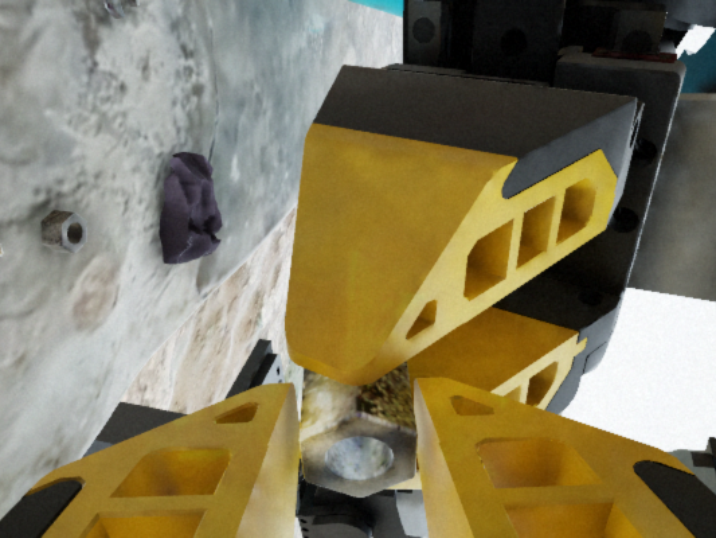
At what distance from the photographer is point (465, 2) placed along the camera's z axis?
0.455 feet

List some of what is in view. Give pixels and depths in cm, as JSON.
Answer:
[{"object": "dark purple cloth", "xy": [194, 223], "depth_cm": 38.0}, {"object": "small hex nut", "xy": [71, 226], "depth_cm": 27.3}]

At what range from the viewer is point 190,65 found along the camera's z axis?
38.1 cm

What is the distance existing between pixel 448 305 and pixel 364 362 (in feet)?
0.053

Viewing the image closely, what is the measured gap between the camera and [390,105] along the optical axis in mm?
103

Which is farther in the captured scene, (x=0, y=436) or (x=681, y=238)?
(x=0, y=436)

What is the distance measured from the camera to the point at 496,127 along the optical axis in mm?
93

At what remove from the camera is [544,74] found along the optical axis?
12.7cm

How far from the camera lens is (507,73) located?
131mm

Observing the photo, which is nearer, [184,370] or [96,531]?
[96,531]

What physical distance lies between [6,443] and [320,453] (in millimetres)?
235

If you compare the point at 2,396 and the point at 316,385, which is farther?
the point at 2,396

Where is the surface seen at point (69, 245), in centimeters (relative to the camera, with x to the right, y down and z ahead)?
(-13.4, -1.1, 26.4)

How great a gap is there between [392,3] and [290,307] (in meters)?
0.399

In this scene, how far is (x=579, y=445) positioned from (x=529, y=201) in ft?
0.127

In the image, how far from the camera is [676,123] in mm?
133

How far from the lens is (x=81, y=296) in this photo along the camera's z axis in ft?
0.962

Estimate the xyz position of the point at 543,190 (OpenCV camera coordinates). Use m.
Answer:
(0.029, -0.012, 0.092)
